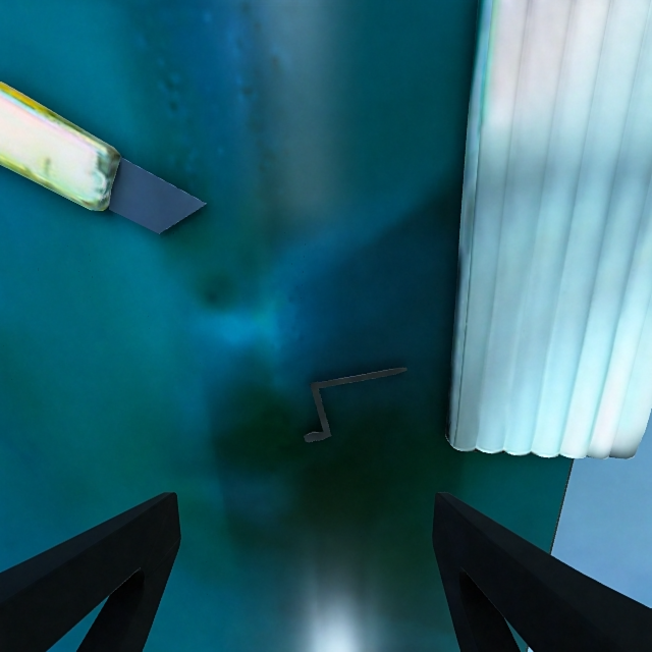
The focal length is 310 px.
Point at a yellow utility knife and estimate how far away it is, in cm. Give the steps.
Location: (61, 146)
Edges: (70, 199), (104, 141)
Apparent span = sqrt((104 - 70)**2 + (199 - 141)**2) = 67 px
Real span ~ 2.4 cm
Distance from the camera = focal length * real span / apparent span = 310 * 2.4 / 67 = 11.1 cm
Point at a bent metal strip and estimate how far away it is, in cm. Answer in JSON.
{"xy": [322, 415], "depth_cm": 14.4}
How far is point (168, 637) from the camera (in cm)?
19.7
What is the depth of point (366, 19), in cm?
10.0
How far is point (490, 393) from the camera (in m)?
0.13
